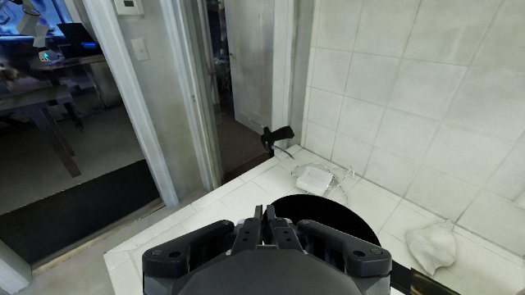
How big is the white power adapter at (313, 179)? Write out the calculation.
True span ≈ 7.9 cm
Edge pixels: (300, 174), (327, 185)
Span in pixels = sqrt((327 - 300)^2 + (185 - 174)^2) = 29 px
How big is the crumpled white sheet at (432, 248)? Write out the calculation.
True span ≈ 8.6 cm
Edge pixels: (427, 228), (437, 267)
Span in pixels = sqrt((437 - 427)^2 + (267 - 228)^2) = 40 px
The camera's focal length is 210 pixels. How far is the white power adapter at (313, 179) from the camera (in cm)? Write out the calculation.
Distance = focal length * true span / span in pixels = 210 * 7.9 / 29 = 57.2 cm
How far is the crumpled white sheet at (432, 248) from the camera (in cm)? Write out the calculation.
Distance = focal length * true span / span in pixels = 210 * 8.6 / 40 = 45.1 cm
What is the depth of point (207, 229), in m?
0.135
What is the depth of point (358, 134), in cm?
59.0
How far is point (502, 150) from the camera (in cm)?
38.8
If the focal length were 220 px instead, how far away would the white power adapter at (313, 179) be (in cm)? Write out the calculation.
Distance = focal length * true span / span in pixels = 220 * 7.9 / 29 = 59.9 cm
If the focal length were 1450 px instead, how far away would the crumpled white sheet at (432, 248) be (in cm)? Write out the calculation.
Distance = focal length * true span / span in pixels = 1450 * 8.6 / 40 = 311.8 cm
